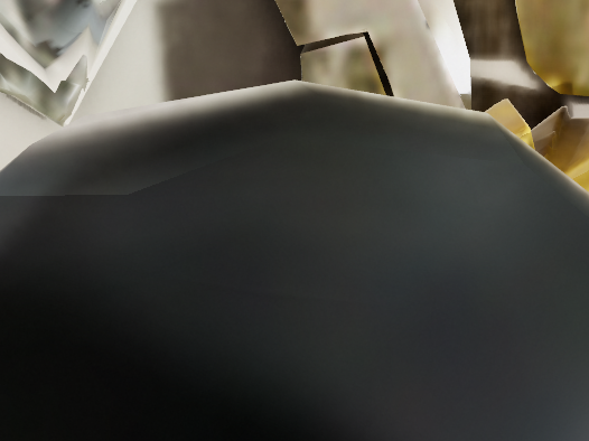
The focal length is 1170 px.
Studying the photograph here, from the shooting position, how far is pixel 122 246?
0.06 meters

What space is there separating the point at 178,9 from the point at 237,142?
12.6cm

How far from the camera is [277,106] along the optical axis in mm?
68

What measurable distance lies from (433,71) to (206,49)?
0.04 m

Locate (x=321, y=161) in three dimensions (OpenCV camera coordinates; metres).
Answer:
(0.002, -0.003, 0.066)

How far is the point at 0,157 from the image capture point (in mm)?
197

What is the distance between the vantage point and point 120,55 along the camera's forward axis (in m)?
0.19

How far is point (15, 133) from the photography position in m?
0.20

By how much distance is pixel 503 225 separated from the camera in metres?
0.07

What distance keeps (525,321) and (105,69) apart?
13.7 centimetres

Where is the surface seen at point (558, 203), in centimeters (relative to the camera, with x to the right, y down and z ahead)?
(1.5, -0.1, 6.7)

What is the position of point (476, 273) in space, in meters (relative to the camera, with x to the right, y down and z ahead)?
(0.010, 0.003, 0.065)

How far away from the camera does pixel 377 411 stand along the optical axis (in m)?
0.06

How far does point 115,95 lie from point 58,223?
0.13 metres

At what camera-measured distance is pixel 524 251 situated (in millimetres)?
66

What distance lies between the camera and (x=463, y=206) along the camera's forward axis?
66 mm
